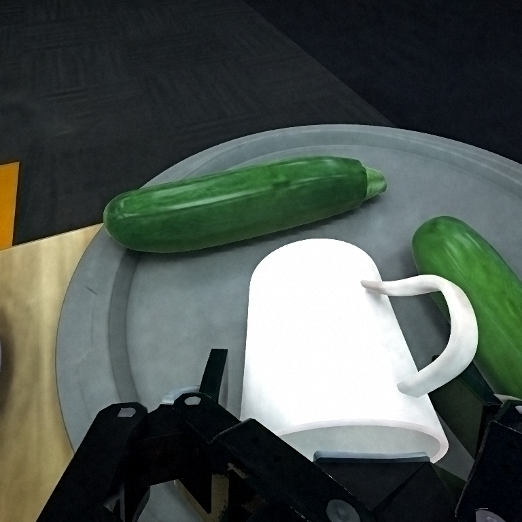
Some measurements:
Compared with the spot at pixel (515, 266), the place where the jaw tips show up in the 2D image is lower.
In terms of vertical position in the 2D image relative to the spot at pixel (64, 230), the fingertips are further down.
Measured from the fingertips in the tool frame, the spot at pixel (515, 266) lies 0.133 meters to the right, 0.029 meters up and 0.069 meters forward.
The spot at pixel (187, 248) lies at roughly 0.226 meters from the camera.
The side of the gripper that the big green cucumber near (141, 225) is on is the left.
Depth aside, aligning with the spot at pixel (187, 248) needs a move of 0.074 meters to the left and 0.041 meters up.
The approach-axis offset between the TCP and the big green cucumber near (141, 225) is 0.052 meters.
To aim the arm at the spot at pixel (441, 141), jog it 0.124 meters to the right and 0.118 meters up.
